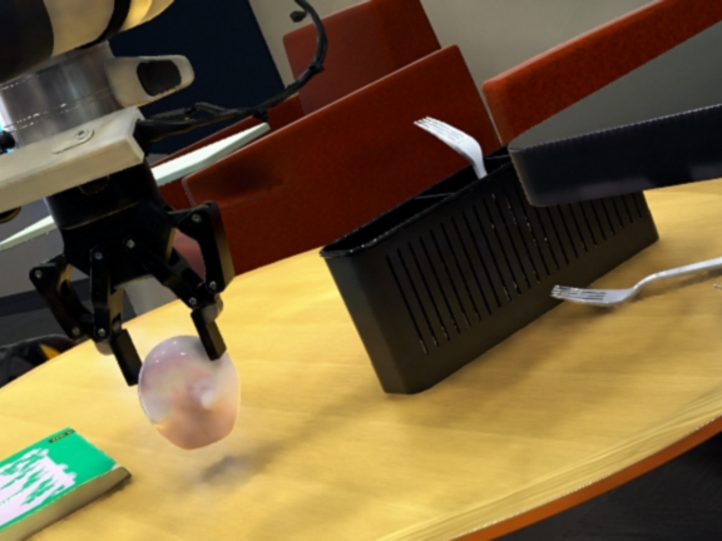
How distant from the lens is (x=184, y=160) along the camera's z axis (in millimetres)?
2276

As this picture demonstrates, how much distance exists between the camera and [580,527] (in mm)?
1847

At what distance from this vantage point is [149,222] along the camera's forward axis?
87.4 centimetres

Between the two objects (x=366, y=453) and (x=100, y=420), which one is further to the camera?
(x=100, y=420)

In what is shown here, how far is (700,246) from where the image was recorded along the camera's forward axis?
0.940 meters

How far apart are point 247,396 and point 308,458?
0.766ft

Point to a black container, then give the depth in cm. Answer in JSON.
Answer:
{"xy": [443, 278], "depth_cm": 89.3}

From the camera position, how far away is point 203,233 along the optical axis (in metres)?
0.867

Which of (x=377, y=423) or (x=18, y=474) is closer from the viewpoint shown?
(x=377, y=423)

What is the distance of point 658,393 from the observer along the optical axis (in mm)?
708

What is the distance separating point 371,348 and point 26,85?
0.954 feet

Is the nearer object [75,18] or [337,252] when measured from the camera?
[75,18]

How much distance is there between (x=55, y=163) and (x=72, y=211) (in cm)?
8.1

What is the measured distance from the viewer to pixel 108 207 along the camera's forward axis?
851 millimetres

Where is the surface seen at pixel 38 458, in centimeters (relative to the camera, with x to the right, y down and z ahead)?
(-27.9, 16.3, 111.9)

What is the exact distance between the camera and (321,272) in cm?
147.1

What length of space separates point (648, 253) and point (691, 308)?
16.4 cm

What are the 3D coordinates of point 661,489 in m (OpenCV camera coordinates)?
(0.429, 0.313, 1.858)
